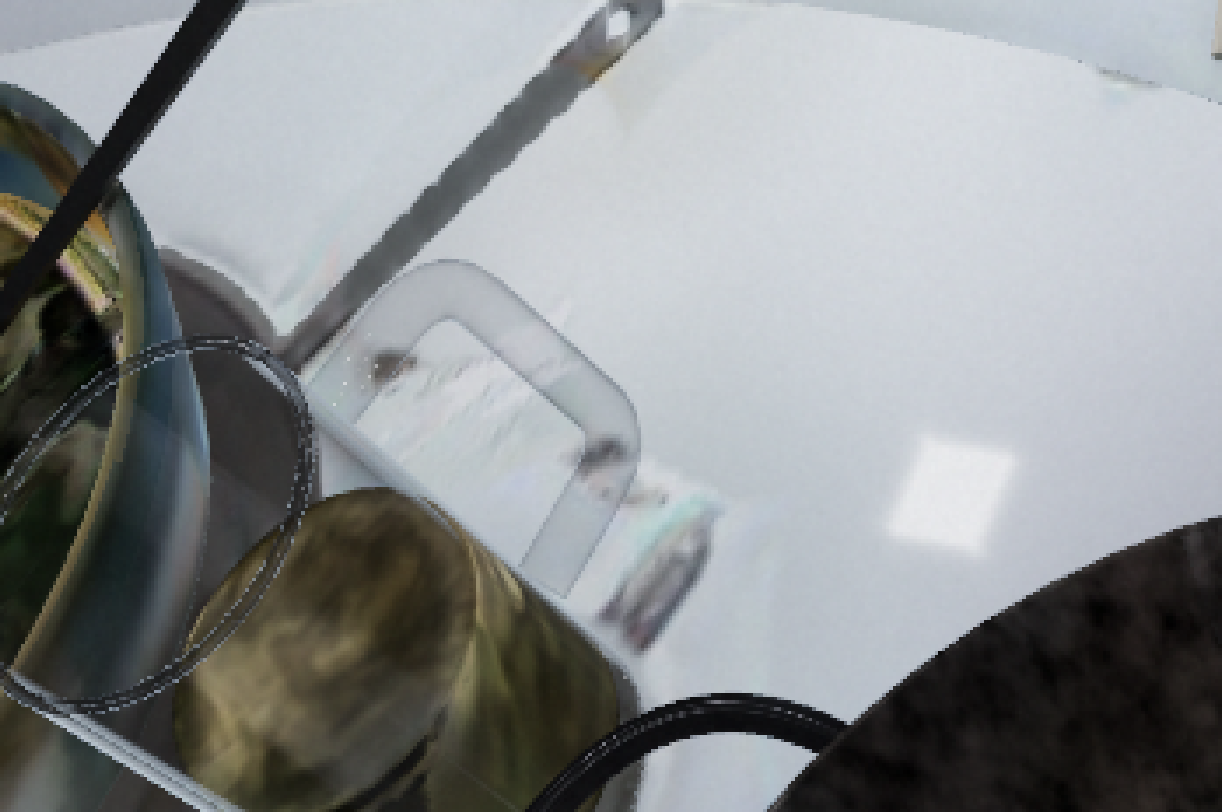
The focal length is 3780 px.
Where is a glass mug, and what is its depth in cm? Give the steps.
Location: (229, 670)
Edges: (196, 808), (509, 287)
Size in pixels = √((509 − 196)² + (808 − 287)²) = 608 px
Real size ≈ 12.1 cm
Depth = focal length × real size / size in pixels = 3780 × 12.1 / 608 = 75.2 cm
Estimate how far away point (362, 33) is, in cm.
100.3
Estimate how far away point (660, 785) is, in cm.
81.3
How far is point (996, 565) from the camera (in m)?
0.802
